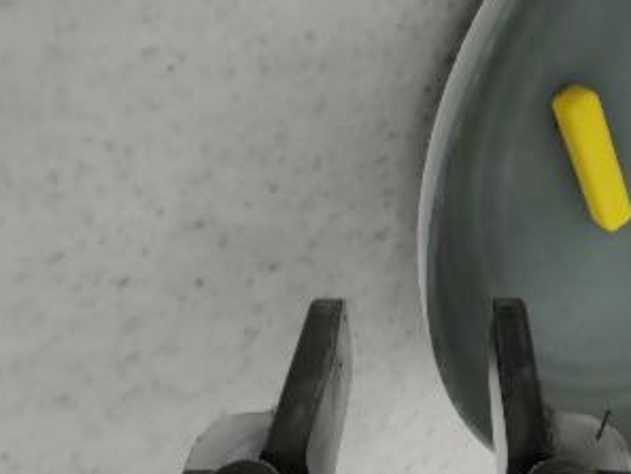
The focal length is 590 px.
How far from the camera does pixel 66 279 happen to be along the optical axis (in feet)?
0.513

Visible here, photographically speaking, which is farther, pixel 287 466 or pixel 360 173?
pixel 360 173

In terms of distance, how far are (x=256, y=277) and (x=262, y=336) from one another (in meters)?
0.021

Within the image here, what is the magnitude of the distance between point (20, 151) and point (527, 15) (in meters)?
0.122

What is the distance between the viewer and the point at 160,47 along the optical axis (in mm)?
133

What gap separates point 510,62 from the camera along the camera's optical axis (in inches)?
5.89

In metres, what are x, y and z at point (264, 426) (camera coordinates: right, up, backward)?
(-0.007, -0.029, -0.103)

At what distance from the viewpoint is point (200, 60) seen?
0.136m

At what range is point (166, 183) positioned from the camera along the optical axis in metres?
0.150

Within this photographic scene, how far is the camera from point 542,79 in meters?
0.155

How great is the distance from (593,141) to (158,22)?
0.378 feet

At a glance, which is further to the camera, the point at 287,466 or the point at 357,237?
the point at 357,237

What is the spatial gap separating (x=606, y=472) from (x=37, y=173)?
125mm

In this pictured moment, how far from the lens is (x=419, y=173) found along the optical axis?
0.544 ft

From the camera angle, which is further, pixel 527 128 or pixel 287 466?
pixel 527 128

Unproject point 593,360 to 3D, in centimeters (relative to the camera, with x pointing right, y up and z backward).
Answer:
(11.2, -5.0, -22.7)

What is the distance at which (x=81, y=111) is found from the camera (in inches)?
5.37

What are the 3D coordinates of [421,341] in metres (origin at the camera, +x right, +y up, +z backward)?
(0.037, -0.034, -0.201)

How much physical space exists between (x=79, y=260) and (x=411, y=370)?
0.109 metres

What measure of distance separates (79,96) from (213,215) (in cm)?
4.1

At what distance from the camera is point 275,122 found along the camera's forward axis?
0.148 metres
